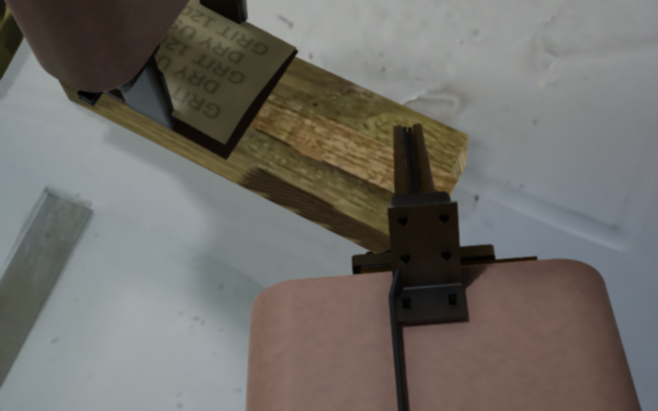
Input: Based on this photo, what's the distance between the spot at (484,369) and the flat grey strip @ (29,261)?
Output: I get 28.0 cm.
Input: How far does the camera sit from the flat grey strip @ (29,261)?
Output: Depth: 61.4 cm.
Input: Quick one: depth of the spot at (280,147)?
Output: Depth: 59.5 cm.
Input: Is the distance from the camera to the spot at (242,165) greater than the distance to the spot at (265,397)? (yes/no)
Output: Yes.
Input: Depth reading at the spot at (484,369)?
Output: Maybe 43.7 cm.
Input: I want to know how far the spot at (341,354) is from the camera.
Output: 44.7 cm.
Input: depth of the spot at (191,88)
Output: 57.4 cm or so.
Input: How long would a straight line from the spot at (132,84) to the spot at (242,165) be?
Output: roughly 11.6 cm
